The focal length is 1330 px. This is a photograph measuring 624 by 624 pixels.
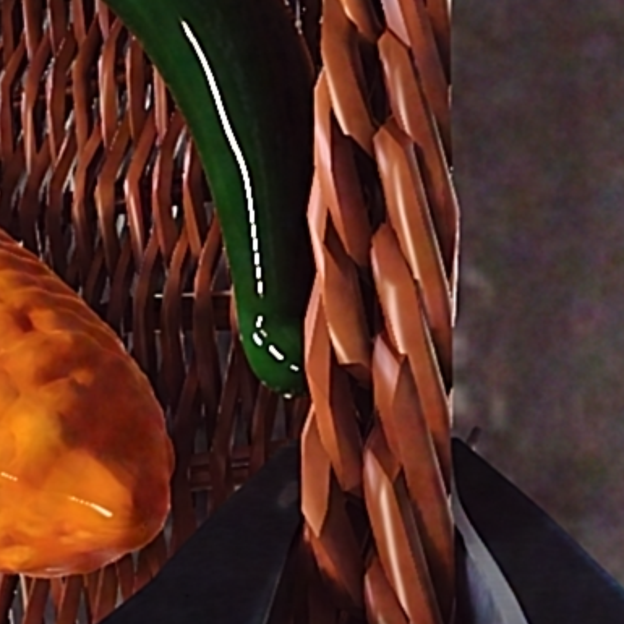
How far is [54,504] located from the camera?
0.476ft

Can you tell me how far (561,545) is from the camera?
10.6 cm

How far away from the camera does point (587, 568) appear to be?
0.334ft

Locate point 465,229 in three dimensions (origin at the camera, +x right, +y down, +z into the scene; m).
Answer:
(0.024, -0.013, 0.204)

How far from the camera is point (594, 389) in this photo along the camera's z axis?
18.4 cm

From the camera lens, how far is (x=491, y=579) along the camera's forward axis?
3.88 inches

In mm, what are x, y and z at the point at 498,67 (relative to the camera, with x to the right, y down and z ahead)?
(29, -38, 210)

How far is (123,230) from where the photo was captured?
9.58 inches

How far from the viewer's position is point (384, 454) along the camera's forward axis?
0.106 metres

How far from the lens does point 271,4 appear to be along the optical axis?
175 mm

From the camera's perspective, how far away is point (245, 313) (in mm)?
164

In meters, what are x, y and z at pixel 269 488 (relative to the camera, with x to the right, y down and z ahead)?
(-0.004, 0.016, 0.117)
